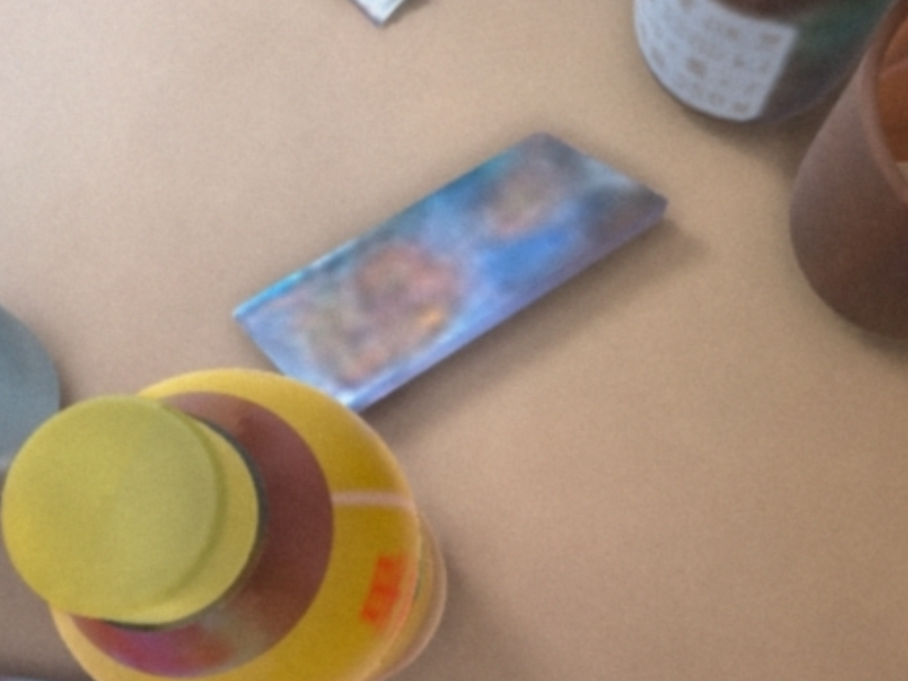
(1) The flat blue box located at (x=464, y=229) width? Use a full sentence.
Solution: Edge to edge, the flat blue box located at (x=464, y=229) spans 5.0cm.
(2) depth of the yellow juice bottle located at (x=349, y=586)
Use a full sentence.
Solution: In this image, the depth of the yellow juice bottle located at (x=349, y=586) is roughly 16.6cm.
